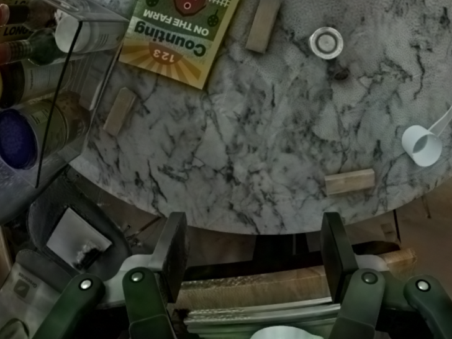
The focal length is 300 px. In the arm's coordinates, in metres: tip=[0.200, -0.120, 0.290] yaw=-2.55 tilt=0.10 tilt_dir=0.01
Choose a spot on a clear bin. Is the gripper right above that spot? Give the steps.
Clear bin: at (71, 90)
Where the gripper would land: (276, 102)
Error right in the image: about -0.254 m
Error up in the image: about 0.044 m
Image right, in the arm's axes = (cos(yaw), sin(yaw)) = (cos(-2.55), sin(-2.55)) = (-0.830, -0.558)
Image up, in the arm's axes = (-sin(yaw), cos(yaw)) = (0.558, -0.830)
Move = error right * image right + error up * image up = -0.254 * (-0.830, -0.558) + 0.044 * (0.558, -0.830) = (0.235, 0.105) m
New position = tip + move = (0.200, -0.120) + (0.235, 0.105) = (0.435, -0.015) m
Distance to move = sqrt(0.235^2 + 0.105^2) = 0.257 m
Lined up (within 0.02 m)? 0.257 >= 0.02, so no
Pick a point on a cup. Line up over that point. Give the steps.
Cup: at (426, 146)
Where the gripper would land: (276, 102)
Error right in the image: about 0.228 m
Error up in the image: about -0.047 m
Image right, in the arm's axes = (cos(yaw), sin(yaw)) = (cos(-2.55), sin(-2.55)) = (-0.830, -0.558)
Image up, in the arm's axes = (-sin(yaw), cos(yaw)) = (0.558, -0.830)
Move = error right * image right + error up * image up = 0.228 * (-0.830, -0.558) + (-0.047) * (0.558, -0.830) = (-0.215, -0.088) m
New position = tip + move = (0.200, -0.120) + (-0.215, -0.088) = (-0.015, -0.208) m
Distance to move = sqrt((-0.215)^2 + (-0.088)^2) = 0.232 m
Lined up before the move (within 0.02 m)? 0.232 >= 0.02, so no
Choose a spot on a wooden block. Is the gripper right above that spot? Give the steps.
Wooden block: at (126, 101)
Where the gripper would land: (276, 102)
Error right in the image: about -0.217 m
Error up in the image: about 0.009 m
Image right, in the arm's axes = (cos(yaw), sin(yaw)) = (cos(-2.55), sin(-2.55)) = (-0.830, -0.558)
Image up, in the arm's axes = (-sin(yaw), cos(yaw)) = (0.558, -0.830)
Move = error right * image right + error up * image up = -0.217 * (-0.830, -0.558) + 0.009 * (0.558, -0.830) = (0.185, 0.114) m
New position = tip + move = (0.200, -0.120) + (0.185, 0.114) = (0.385, -0.006) m
Distance to move = sqrt(0.185^2 + 0.114^2) = 0.217 m
Lined up (within 0.02 m)? 0.217 >= 0.02, so no
